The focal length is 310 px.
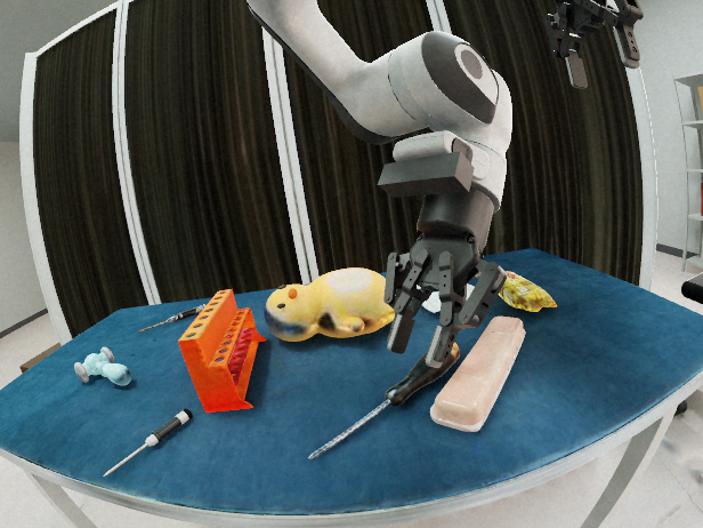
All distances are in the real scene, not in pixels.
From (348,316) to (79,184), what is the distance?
39.89 inches

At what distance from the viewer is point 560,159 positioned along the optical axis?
660 millimetres

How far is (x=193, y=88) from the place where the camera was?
72.5cm

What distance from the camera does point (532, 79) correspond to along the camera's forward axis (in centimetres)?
63.8

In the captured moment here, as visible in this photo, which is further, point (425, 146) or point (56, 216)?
point (56, 216)

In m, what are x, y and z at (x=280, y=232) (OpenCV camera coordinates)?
(-0.195, -0.086, 0.842)

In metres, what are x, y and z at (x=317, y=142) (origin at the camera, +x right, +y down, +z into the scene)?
(-0.090, -0.325, 0.795)

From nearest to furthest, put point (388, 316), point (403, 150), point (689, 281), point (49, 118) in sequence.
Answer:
1. point (403, 150)
2. point (388, 316)
3. point (49, 118)
4. point (689, 281)

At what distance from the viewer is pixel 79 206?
0.757m

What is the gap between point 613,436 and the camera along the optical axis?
0.169 metres

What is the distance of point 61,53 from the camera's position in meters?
0.606

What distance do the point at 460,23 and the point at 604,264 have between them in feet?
2.628

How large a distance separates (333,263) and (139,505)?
0.744m

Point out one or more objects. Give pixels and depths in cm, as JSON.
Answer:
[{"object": "pink long box", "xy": [493, 362], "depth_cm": 28.1}, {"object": "black screwdriver", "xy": [412, 382], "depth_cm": 28.8}, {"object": "yellow snack bag", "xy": [511, 290], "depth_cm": 43.3}, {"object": "yellow plush toy", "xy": [302, 310], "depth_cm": 41.8}, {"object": "orange rack", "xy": [223, 383], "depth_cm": 29.2}]

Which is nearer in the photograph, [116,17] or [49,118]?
[116,17]

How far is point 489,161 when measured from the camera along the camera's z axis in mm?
277

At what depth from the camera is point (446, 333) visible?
26.8cm

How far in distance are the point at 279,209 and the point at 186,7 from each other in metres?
0.749
